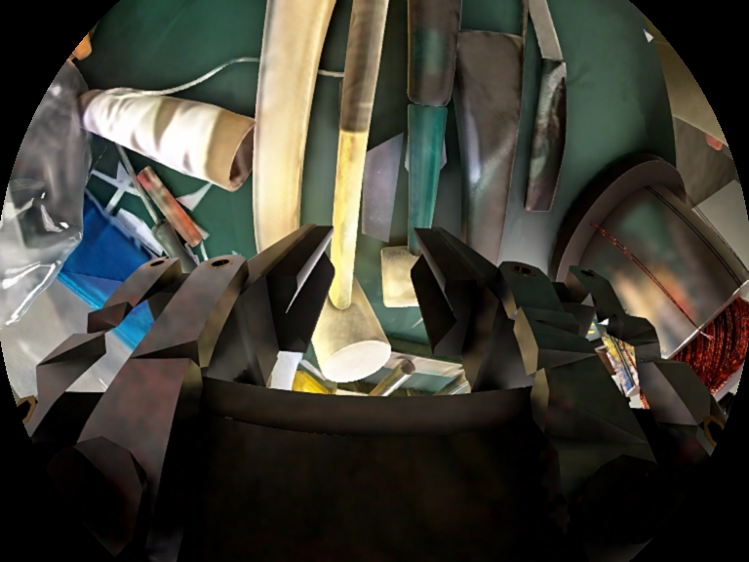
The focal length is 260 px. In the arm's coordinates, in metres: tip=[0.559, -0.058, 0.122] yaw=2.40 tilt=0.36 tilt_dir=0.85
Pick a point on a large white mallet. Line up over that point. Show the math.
Large white mallet: pixel (347, 344)
Spot straight below the gripper: (374, 181)
Offset right in the picture ≈ -0.015 m
Offset up in the picture ≈ -0.074 m
Picture right, in the arm's axes = (cos(yaw), sin(yaw)) = (cos(2.40), sin(2.40)) = (-0.737, 0.675)
Picture up, in the arm's axes = (-sin(yaw), cos(yaw)) = (-0.675, -0.737)
Move = offset right × picture right + offset up × picture up = -0.015 × (-0.737, 0.675) + (-0.074) × (-0.675, -0.737) = (0.061, 0.044) m
Goal = tip + move = (0.559, -0.058) + (0.061, 0.044) = (0.620, -0.014) m
Length of the move = √(0.061² + 0.044²) = 0.075 m
Lined up to begin with (within 0.02 m)? 0.075 ≥ 0.02, so no
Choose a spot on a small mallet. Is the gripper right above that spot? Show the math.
Small mallet: pixel (430, 28)
Spot straight below the gripper: (374, 181)
Offset right in the picture ≈ 0.025 m
Offset up in the picture ≈ 0.097 m
Picture right, in the arm's axes = (cos(yaw), sin(yaw)) = (cos(2.40), sin(2.40)) = (-0.737, 0.675)
Picture up, in the arm's axes = (-sin(yaw), cos(yaw)) = (-0.675, -0.737)
Move = offset right × picture right + offset up × picture up = 0.025 × (-0.737, 0.675) + 0.097 × (-0.675, -0.737) = (-0.084, -0.055) m
Goal = tip + move = (0.559, -0.058) + (-0.084, -0.055) = (0.475, -0.113) m
Length of the move = √((-0.084)² + (-0.055)²) = 0.100 m
Lined up (within 0.02 m)? 0.100 ≥ 0.02, so no
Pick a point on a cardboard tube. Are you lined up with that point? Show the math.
Cardboard tube: pixel (193, 132)
Spot straight below the gripper: (374, 181)
Offset right in the picture ≈ -0.101 m
Offset up in the picture ≈ 0.051 m
Picture right, in the arm's axes = (cos(yaw), sin(yaw)) = (cos(2.40), sin(2.40)) = (-0.737, 0.675)
Picture up, in the arm's axes = (-sin(yaw), cos(yaw)) = (-0.675, -0.737)
Move = offset right × picture right + offset up × picture up = -0.101 × (-0.737, 0.675) + 0.051 × (-0.675, -0.737) = (0.040, -0.106) m
Goal = tip + move = (0.559, -0.058) + (0.040, -0.106) = (0.599, -0.164) m
Length of the move = √(0.040² + (-0.106)²) = 0.113 m
Lined up (within 0.02 m)? 0.113 ≥ 0.02, so no
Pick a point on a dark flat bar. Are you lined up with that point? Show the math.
Dark flat bar: pixel (496, 98)
Spot straight below the gripper: (374, 181)
Offset right in the picture ≈ 0.067 m
Offset up in the picture ≈ 0.065 m
Picture right, in the arm's axes = (cos(yaw), sin(yaw)) = (cos(2.40), sin(2.40)) = (-0.737, 0.675)
Picture up, in the arm's axes = (-sin(yaw), cos(yaw)) = (-0.675, -0.737)
Move = offset right × picture right + offset up × picture up = 0.067 × (-0.737, 0.675) + 0.065 × (-0.675, -0.737) = (-0.093, -0.003) m
Goal = tip + move = (0.559, -0.058) + (-0.093, -0.003) = (0.466, -0.061) m
Length of the move = √((-0.093)² + (-0.003)²) = 0.093 m
Lined up (within 0.02 m)? 0.093 ≥ 0.02, so no
